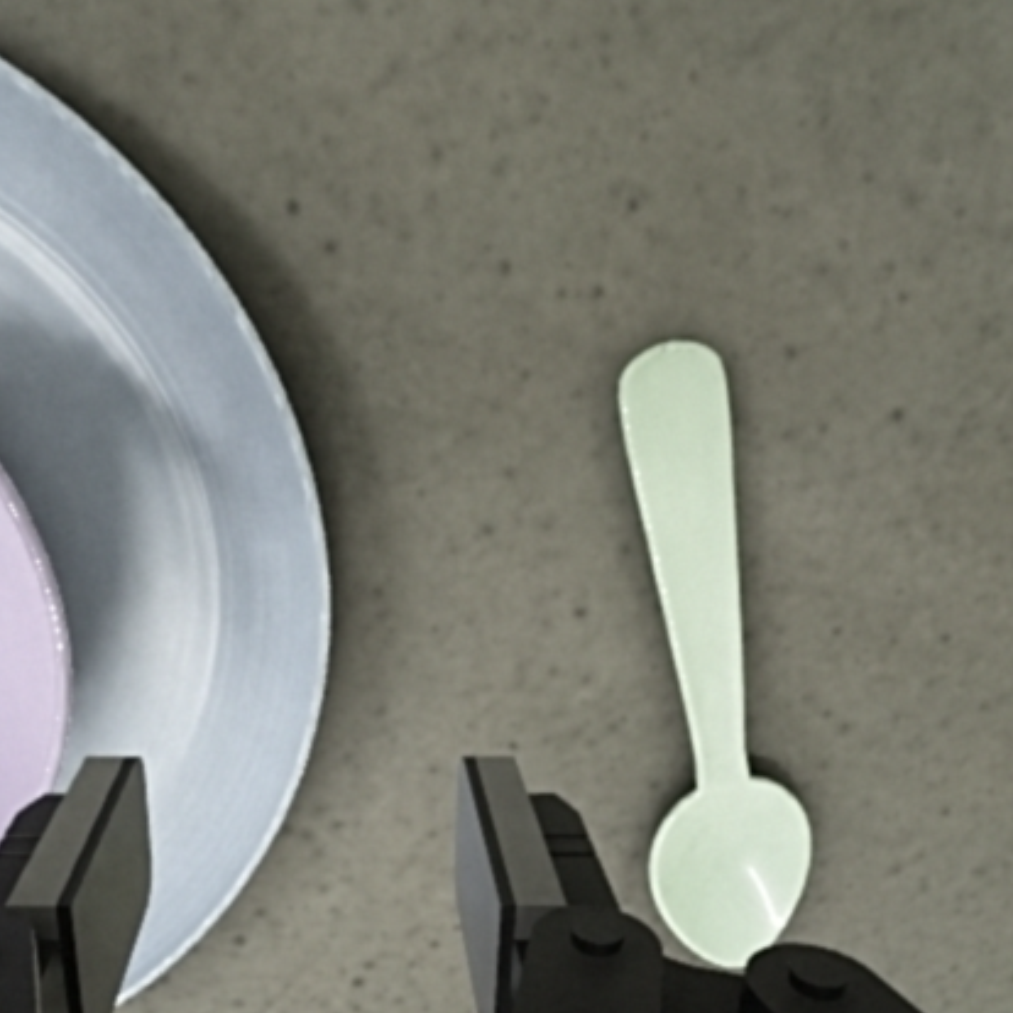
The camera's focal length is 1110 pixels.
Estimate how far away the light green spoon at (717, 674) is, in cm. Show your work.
Physical span ~ 15.7 cm
Opposite edges: (697, 342), (736, 966)
Span in pixels = sqrt((736 - 697)**2 + (966 - 342)**2) = 625 px
Distance = focal length * physical span / span in pixels = 1110 * 15.7 / 625 = 27.9 cm
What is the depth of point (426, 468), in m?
0.246
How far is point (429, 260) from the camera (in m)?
0.231
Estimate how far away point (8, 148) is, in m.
0.208
